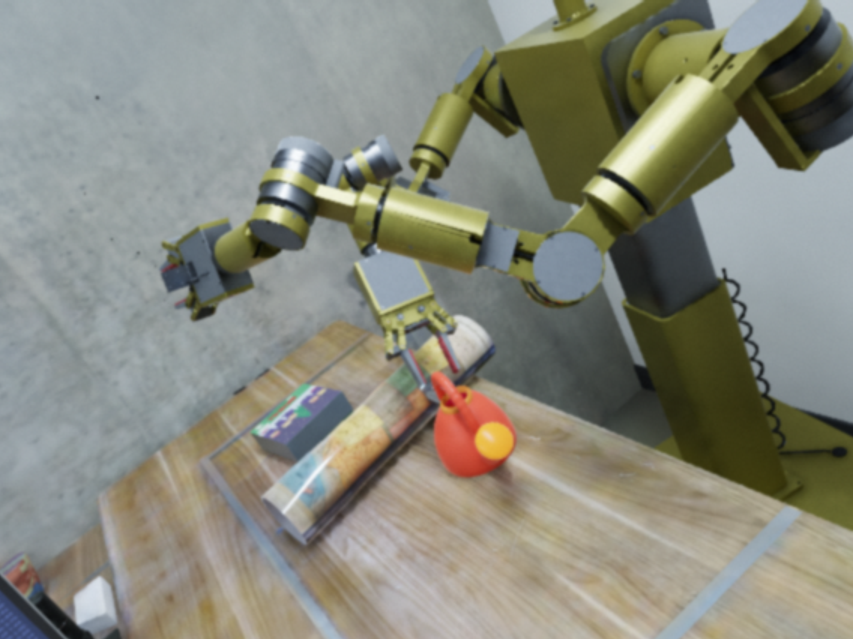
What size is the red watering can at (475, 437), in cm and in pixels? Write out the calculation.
Physical span ≈ 13.5 cm
Opposite edges: (465, 385), (482, 473)
Span in pixels = √((482 − 465)² + (473 − 385)²) = 90 px
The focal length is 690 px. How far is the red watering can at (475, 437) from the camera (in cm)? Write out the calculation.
Depth = focal length × physical span ÷ span in pixels = 690 × 13.5 ÷ 90 = 103.5 cm
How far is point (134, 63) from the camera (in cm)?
150.8
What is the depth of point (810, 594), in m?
0.66
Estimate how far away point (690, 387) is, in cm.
129.5
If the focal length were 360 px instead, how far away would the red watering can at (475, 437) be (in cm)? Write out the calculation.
Depth = focal length × physical span ÷ span in pixels = 360 × 13.5 ÷ 90 = 54.0 cm
